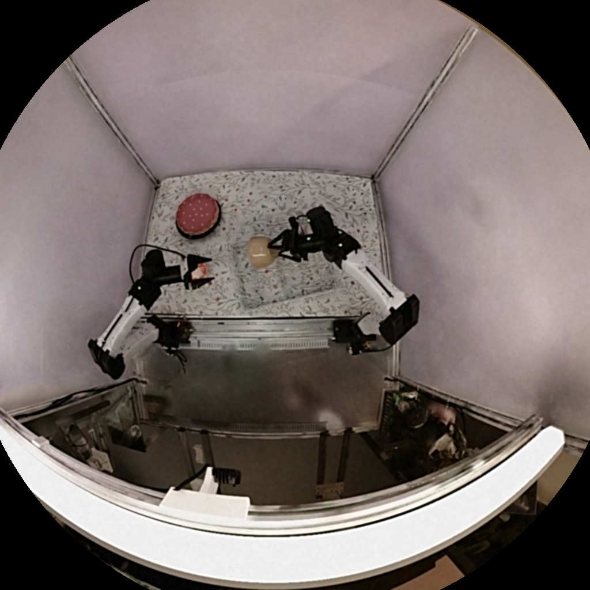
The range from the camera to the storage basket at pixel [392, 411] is 0.82 meters.
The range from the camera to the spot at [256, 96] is 0.58 meters.
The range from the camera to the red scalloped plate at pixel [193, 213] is 0.89 meters.
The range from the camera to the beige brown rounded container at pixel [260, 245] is 0.69 meters.
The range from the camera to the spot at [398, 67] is 0.41 meters.
